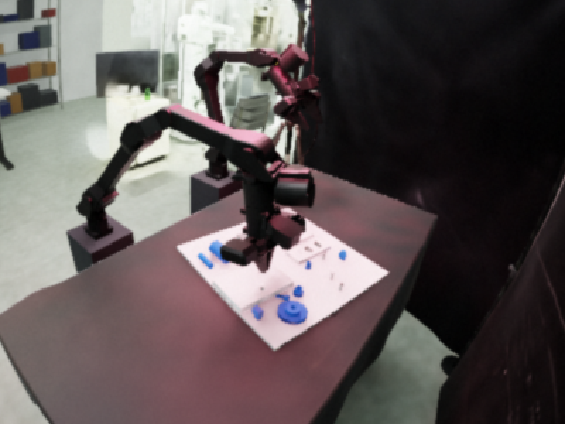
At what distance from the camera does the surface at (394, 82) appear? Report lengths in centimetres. around 164.4 centimetres
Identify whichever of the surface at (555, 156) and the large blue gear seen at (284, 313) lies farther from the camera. the surface at (555, 156)
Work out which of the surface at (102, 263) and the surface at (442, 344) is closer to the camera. the surface at (102, 263)
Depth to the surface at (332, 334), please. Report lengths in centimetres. around 68.8 centimetres
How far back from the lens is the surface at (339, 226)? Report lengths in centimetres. around 105.0 centimetres
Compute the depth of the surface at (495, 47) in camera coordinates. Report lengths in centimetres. around 109.5 centimetres
